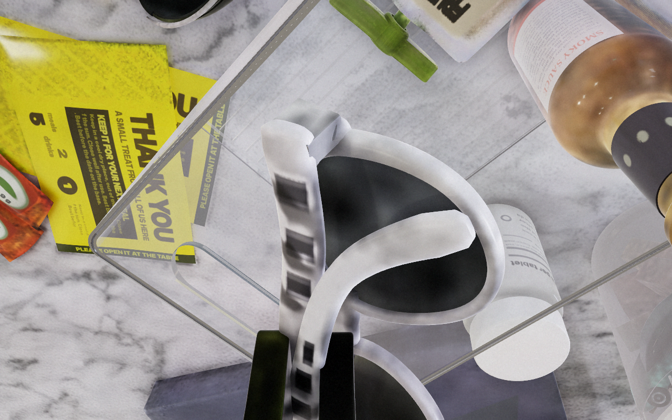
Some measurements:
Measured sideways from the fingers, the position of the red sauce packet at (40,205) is 19 cm left.
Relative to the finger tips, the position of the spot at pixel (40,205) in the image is higher.
